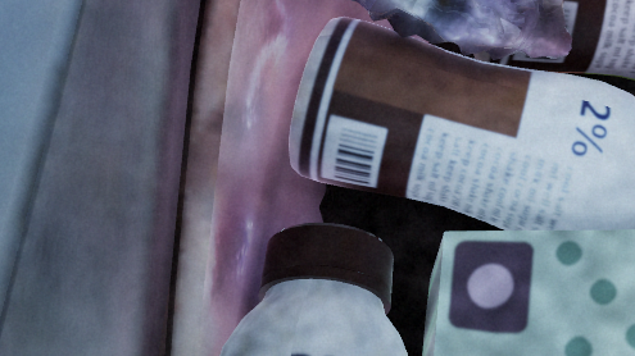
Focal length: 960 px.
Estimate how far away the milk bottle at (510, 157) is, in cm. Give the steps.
Real size: about 4.9 cm
Opposite edges: (493, 225), (533, 70)
Apparent size = sqrt((533 - 493)^2 + (225 - 70)^2) = 160 px
Depth = focal length * real size / apparent size = 960 * 4.9 / 160 = 29.4 cm
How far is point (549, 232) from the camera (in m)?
0.271
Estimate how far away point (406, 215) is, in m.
0.314
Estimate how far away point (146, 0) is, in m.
0.233
